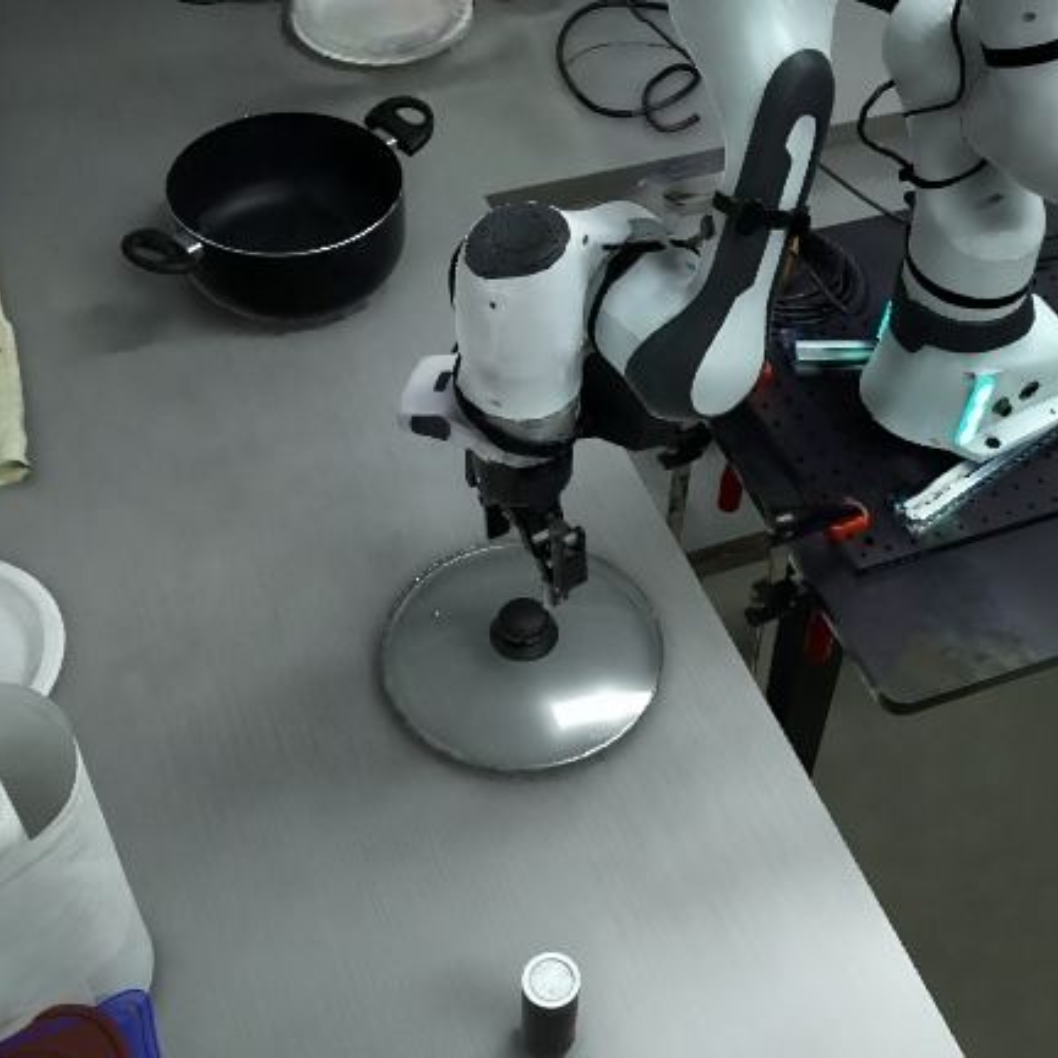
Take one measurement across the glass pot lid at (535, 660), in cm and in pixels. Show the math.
True size ≈ 24.5 cm
Opposite edges: (382, 632), (658, 683)
Apparent size = √((658 - 382)² + (683 - 632)²) = 281 px
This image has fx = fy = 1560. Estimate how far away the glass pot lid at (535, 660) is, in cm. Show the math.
Depth = focal length × true size / apparent size = 1560 × 24.5 / 281 = 136.0 cm
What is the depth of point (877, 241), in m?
1.719
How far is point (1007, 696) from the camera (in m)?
2.501
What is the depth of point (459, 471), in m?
1.510
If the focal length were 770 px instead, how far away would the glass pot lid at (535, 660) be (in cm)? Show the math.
Depth = focal length × true size / apparent size = 770 × 24.5 / 281 = 67.1 cm
